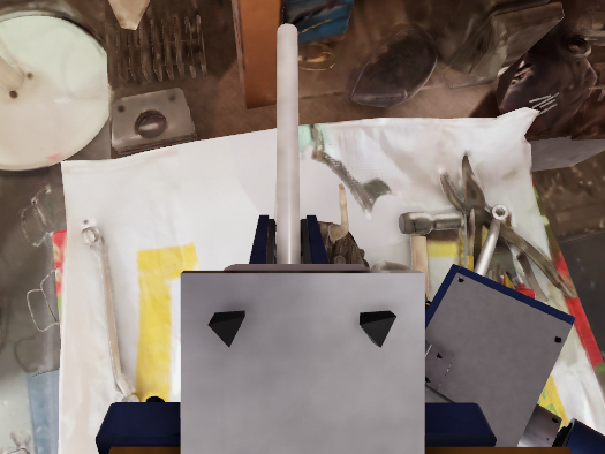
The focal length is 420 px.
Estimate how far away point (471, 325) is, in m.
0.293
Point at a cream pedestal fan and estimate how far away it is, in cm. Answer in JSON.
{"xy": [57, 73], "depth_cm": 89.9}
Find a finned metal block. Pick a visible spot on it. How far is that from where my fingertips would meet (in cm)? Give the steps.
Where the fingertips would meet: pixel (287, 247), depth ≈ 16.0 cm
Finned metal block: pixel (150, 55), depth ≈ 69.7 cm
Ahead = object depth - fingertip depth = 69.7 - 16.0 = 53.7 cm
Right of the fingertips ≈ -22.1 cm
Down from the fingertips ≈ -26.6 cm
Total distance = √(ahead² + right² + down²) = √(53.7² + (-22.1)² + (-26.6)²) = 63.9 cm
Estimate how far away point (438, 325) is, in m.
0.301
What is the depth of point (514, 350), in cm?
27.6
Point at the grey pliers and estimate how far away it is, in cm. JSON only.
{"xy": [477, 204], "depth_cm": 56.6}
